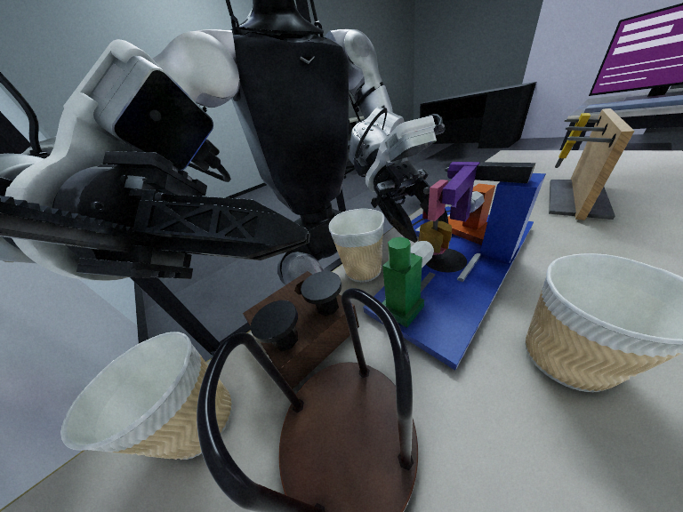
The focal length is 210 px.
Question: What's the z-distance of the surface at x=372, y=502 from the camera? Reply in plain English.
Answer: Looks like 12.8 centimetres.

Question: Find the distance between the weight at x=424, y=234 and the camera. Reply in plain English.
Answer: About 25.3 centimetres from the camera.

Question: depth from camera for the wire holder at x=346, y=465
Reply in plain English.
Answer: Close to 14.3 centimetres.

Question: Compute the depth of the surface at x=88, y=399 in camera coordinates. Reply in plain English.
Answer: Depth: 14.2 centimetres.

